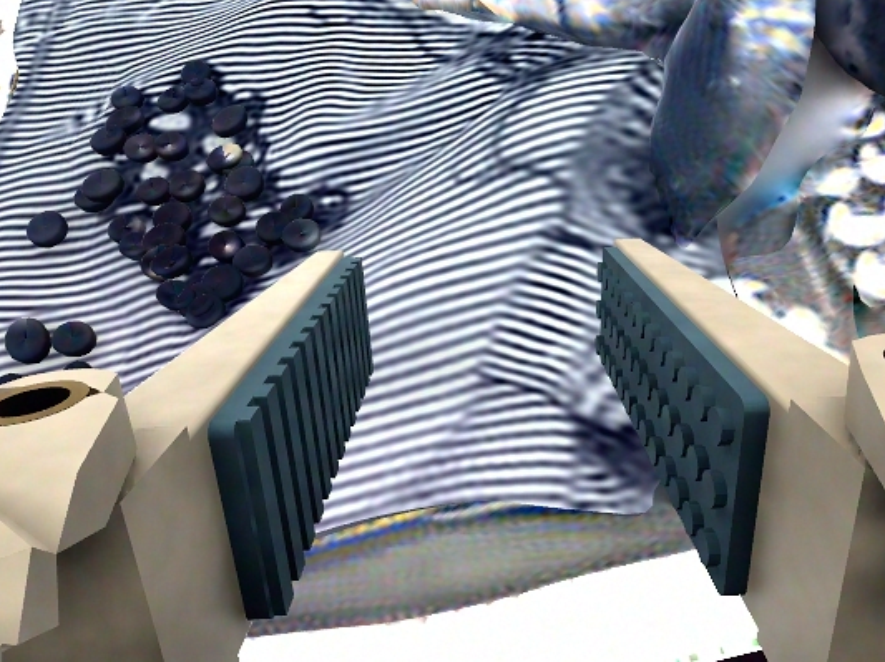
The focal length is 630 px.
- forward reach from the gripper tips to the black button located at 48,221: 16.1 centimetres.
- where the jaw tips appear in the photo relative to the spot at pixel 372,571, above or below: Above.
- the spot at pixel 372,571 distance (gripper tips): 13.6 centimetres.
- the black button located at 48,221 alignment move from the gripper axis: Left: 17.0 centimetres, then down: 1.4 centimetres.
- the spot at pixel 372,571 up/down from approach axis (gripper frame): Down: 11.2 centimetres.
